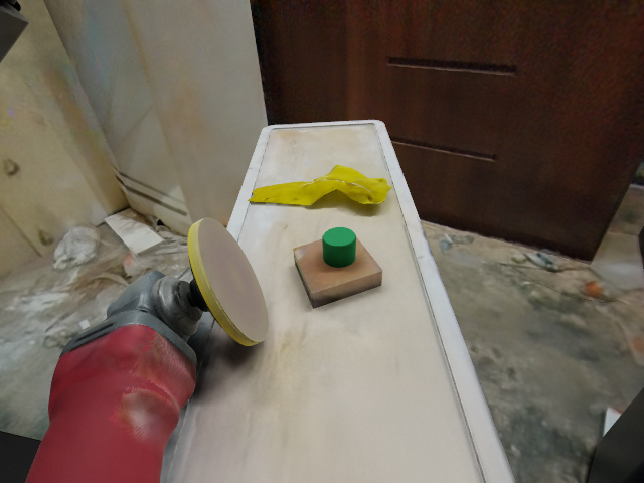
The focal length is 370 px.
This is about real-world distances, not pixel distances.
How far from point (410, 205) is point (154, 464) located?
0.34 metres

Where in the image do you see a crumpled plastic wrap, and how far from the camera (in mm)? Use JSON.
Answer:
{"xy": [68, 255], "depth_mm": 1495}

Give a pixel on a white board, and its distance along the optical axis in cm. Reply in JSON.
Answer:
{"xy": [132, 233], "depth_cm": 158.9}

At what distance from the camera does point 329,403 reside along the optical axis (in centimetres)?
24.7

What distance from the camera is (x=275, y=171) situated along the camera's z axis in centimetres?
52.2

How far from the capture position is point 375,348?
0.28 metres

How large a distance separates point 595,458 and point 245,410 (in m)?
0.91

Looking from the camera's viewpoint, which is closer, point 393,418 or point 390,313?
point 393,418

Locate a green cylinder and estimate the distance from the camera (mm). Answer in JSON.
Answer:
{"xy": [337, 256], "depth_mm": 317}

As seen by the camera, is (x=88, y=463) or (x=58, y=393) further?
(x=58, y=393)

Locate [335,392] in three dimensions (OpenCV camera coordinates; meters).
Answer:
(0.009, 0.103, 0.253)

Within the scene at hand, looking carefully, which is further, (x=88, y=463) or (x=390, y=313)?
(x=390, y=313)

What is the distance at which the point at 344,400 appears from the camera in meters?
0.25

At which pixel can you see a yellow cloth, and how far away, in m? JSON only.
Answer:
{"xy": [373, 194], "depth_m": 0.426}

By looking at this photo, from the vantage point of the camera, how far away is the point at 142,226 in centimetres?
162.8

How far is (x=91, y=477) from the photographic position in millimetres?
166

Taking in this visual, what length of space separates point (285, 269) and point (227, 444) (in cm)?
16.2

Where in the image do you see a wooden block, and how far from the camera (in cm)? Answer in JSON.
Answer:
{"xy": [364, 272], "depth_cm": 32.0}

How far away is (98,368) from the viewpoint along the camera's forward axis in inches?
8.00

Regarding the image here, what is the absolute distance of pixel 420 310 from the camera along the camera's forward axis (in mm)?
307

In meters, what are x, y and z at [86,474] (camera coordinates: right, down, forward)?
(-0.105, 0.104, 0.166)

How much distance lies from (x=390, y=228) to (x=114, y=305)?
0.27 m
